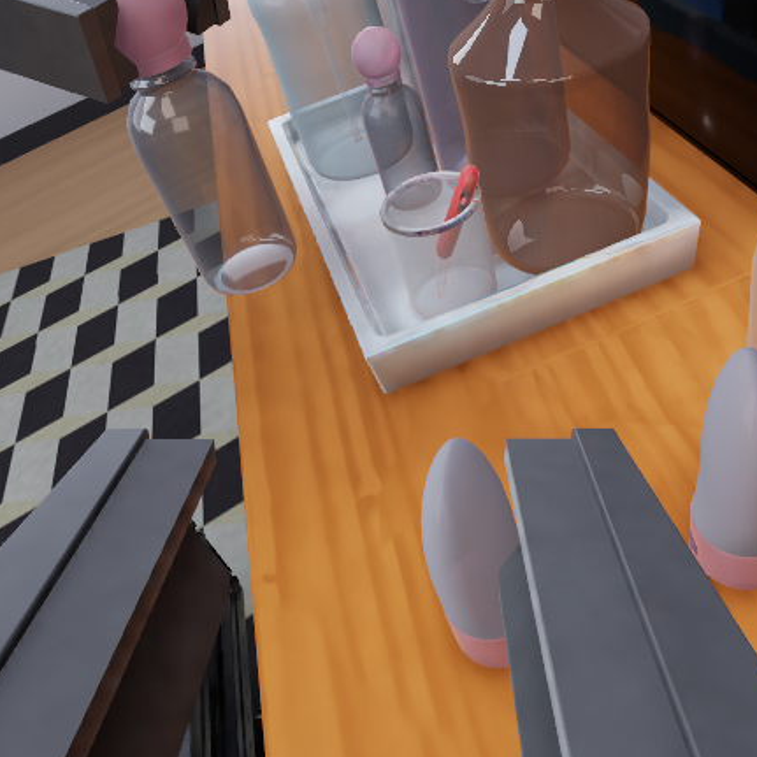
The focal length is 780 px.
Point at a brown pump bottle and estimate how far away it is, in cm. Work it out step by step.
Location: (568, 67)
Edge pixels: (462, 121), (647, 83)
Size in pixels = √((647 − 462)² + (121 − 83)²) = 189 px
Physical size ≈ 7.4 cm
Distance = focal length × physical size ÷ size in pixels = 780 × 7.4 ÷ 189 = 30.5 cm
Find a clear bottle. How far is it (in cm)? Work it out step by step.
Location: (181, 144)
Edge pixels: (162, 72), (261, 289)
Size in pixels = √((261 − 162)² + (289 − 72)²) = 239 px
Physical size ≈ 6.8 cm
Distance = focal length × physical size ÷ size in pixels = 780 × 6.8 ÷ 239 = 22.2 cm
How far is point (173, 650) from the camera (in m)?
0.078
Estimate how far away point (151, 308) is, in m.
1.769
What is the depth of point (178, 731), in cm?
7.3
